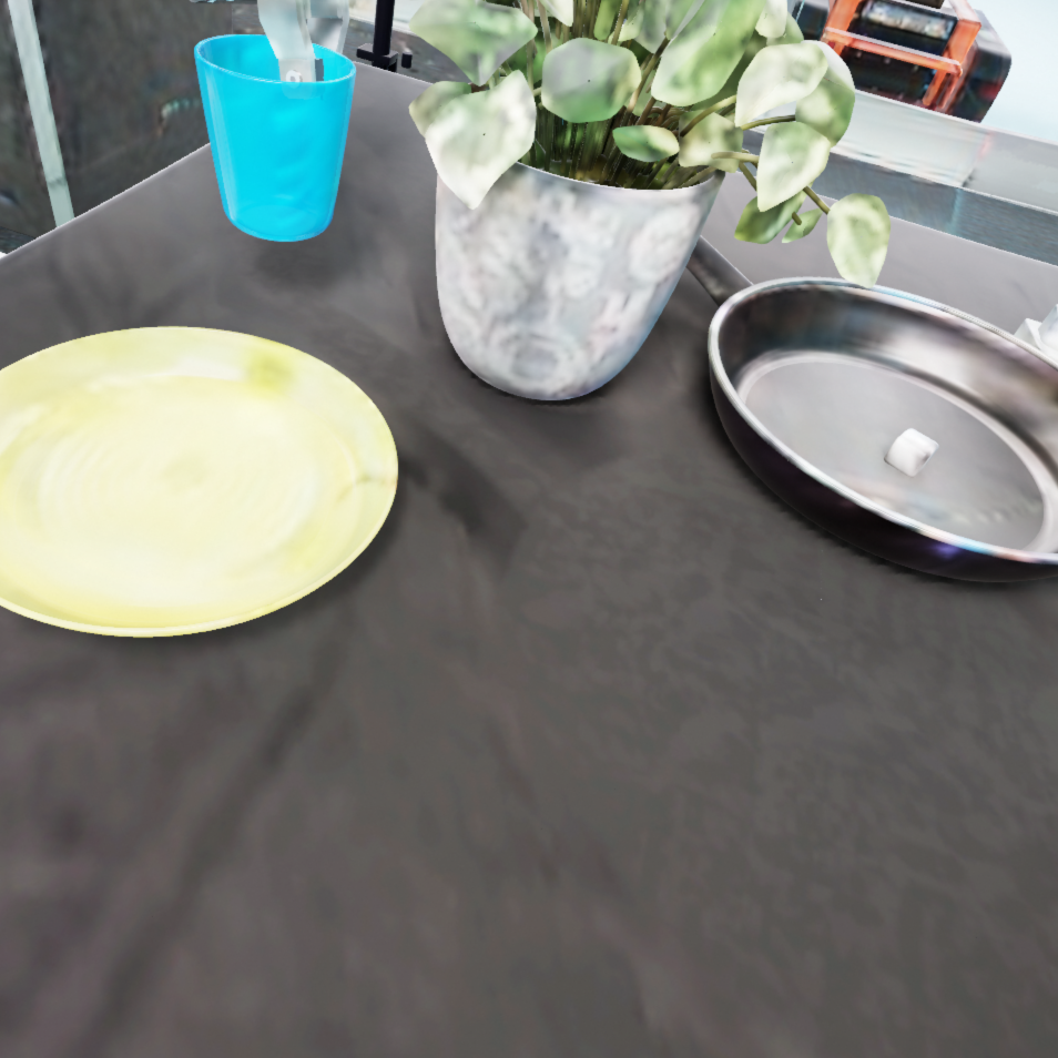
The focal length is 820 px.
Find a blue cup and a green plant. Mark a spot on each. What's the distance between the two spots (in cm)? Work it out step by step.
Blue cup: pixel (256, 142), depth ≈ 38.6 cm
Green plant: pixel (593, 173), depth ≈ 39.5 cm
Gap in the image plane ≈ 16.1 cm
Depth gap = 39.5 - 38.6 = 0.9 cm
Total distance = sqrt(gap in the image plane^2 + depth gap^2) = sqrt(16.1^2 + 0.9^2) = 16.1 cm
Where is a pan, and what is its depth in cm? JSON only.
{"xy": [1047, 485], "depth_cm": 45.2}
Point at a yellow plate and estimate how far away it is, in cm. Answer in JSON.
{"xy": [84, 496], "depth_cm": 33.5}
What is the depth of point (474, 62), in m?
0.309
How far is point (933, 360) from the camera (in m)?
0.512
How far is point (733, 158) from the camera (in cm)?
34.5
